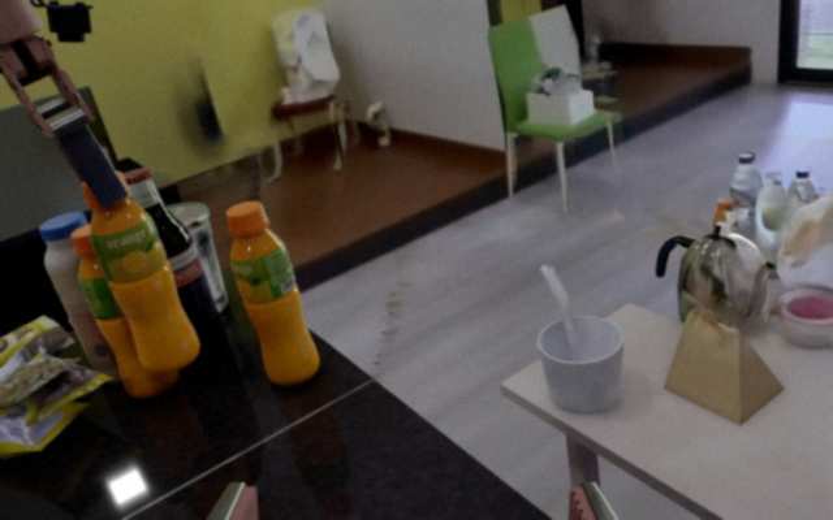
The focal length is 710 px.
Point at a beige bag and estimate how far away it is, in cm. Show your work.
Position in the image: (737, 384)
Endpoints: (707, 409), (744, 335)
Apparent size = √((744 − 707)² + (409 − 335)²) = 83 px
Actual size ≈ 13.0 cm
Distance = focal length × actual size ÷ apparent size = 710 × 13.0 ÷ 83 = 111.2 cm
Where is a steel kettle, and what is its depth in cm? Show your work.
Position in the image: (716, 284)
Endpoints: (656, 262), (768, 284)
Apparent size = √((768 − 656)² + (284 − 262)²) = 114 px
Actual size ≈ 21.0 cm
Distance = focal length × actual size ÷ apparent size = 710 × 21.0 ÷ 114 = 130.8 cm
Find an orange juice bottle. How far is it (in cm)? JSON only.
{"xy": [129, 252], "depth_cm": 52.7}
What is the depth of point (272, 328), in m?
0.597
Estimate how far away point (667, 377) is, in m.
1.186
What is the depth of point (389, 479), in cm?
50.2
